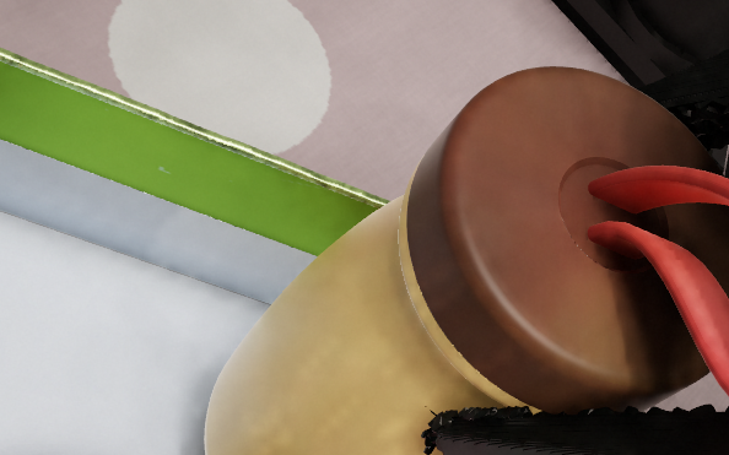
Question: What's the depth to the spot at x=339, y=63? Measure in inches. Number only.
Answer: 16.0

Question: Between the spot at x=49, y=187 and the spot at x=610, y=135, which is further from where the shot was taken?
Answer: spot at x=49, y=187

Question: Work out how far the spot at x=681, y=142 is from the camera's viewpoint. Measure in inches. Number only.
Answer: 8.3

Question: The spot at x=395, y=150 and the spot at x=609, y=450: which is further from the camera?
Answer: spot at x=395, y=150

Question: How far is the spot at x=395, y=150 away from the spot at x=339, y=63? Measure in inches. Number only.
Answer: 1.4

Question: I'm checking: the spot at x=341, y=103 further than 8.8 inches from the camera?
Answer: yes

